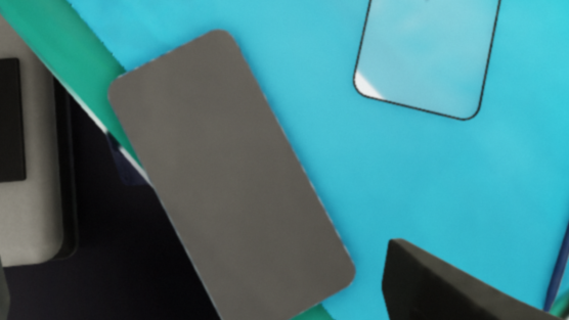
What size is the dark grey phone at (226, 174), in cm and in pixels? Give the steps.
Real size ≈ 15.0 cm
Edge pixels: (164, 53), (299, 314)
Apparent size = √((299 - 164)² + (314 - 53)²) = 294 px
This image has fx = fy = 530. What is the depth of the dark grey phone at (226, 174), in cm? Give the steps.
Depth = focal length · real size / apparent size = 530 · 15.0 / 294 = 27.0 cm
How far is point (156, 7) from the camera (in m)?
0.28
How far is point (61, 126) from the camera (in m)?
0.95
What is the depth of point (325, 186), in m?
0.28
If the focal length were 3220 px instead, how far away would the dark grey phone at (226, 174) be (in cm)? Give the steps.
Depth = focal length · real size / apparent size = 3220 · 15.0 / 294 = 164.3 cm
